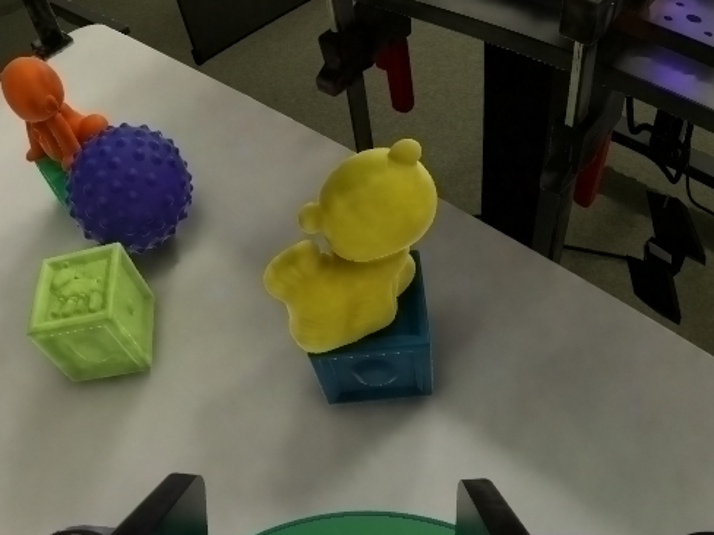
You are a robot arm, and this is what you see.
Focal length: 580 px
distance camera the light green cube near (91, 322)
Close to 277 mm.

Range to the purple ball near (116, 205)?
Roughly 318 mm.

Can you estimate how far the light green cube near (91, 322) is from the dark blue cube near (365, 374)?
Around 142 mm.

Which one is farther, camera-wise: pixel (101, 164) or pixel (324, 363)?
Pixel (101, 164) is further away.

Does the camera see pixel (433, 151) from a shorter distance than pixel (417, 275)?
no

